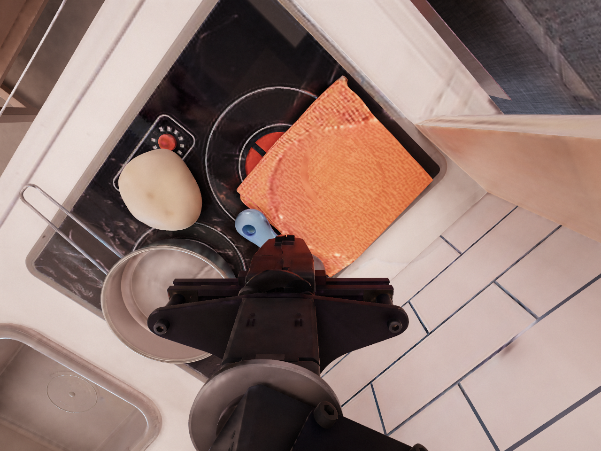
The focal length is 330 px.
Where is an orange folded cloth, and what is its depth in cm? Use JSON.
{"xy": [358, 169], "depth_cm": 23.1}
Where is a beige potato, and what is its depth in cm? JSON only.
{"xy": [144, 181], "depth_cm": 20.0}
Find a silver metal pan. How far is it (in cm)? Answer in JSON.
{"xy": [128, 298], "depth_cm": 26.4}
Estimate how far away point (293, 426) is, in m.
0.071
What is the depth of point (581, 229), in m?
0.159
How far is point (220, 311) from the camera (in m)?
0.125
